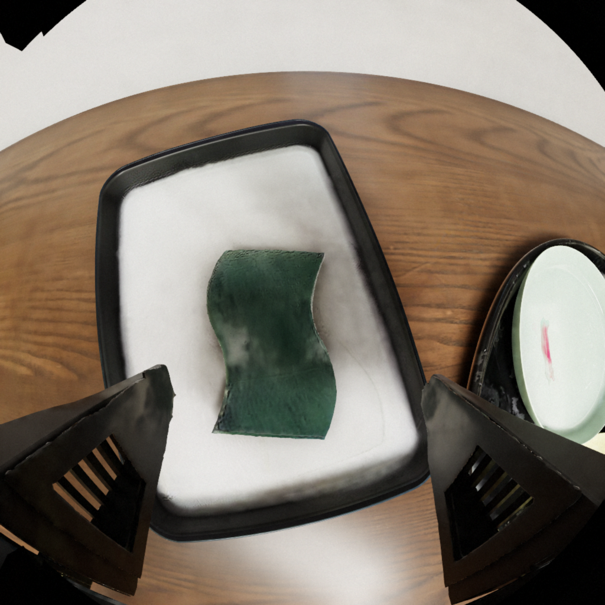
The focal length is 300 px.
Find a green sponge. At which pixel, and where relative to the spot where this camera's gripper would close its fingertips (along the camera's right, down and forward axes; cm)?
[249, 330], offset (-2.9, -1.3, 7.0)

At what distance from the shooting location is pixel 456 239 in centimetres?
22.8

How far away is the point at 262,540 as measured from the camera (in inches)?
6.34

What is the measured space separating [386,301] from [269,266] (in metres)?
0.07

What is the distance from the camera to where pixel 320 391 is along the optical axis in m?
0.16

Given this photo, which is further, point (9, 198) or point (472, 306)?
point (9, 198)

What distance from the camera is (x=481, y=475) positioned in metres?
0.07

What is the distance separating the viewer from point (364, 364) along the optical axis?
17.9 cm

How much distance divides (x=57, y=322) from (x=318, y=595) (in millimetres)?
311

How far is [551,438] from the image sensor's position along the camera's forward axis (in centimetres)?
4.4

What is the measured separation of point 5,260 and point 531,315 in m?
0.53

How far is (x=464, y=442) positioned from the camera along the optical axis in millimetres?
66

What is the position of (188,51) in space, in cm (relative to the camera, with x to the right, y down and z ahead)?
(-13.2, -28.9, 23.7)

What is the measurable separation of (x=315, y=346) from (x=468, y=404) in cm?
10.6

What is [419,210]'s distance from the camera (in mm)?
234

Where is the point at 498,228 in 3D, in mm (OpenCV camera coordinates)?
(186, -70, 234)

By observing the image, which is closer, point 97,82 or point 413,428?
point 413,428

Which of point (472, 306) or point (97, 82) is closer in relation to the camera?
point (472, 306)
